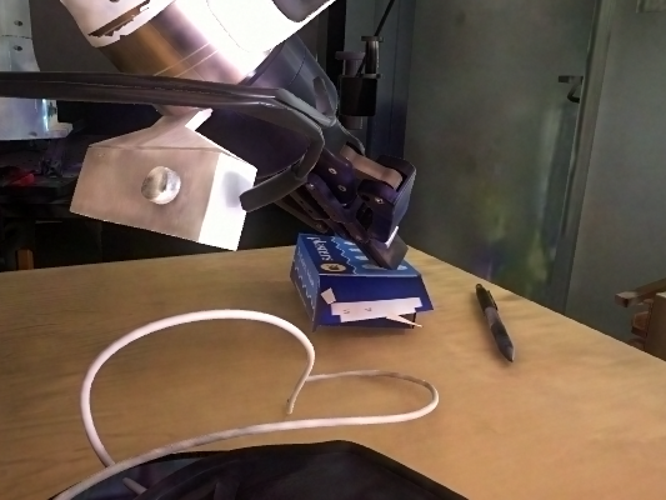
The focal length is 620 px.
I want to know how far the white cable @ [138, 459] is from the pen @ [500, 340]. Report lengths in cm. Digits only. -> 26.4
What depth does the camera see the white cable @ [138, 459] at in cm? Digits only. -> 20.3
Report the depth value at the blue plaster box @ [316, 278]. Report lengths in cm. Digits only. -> 40.8
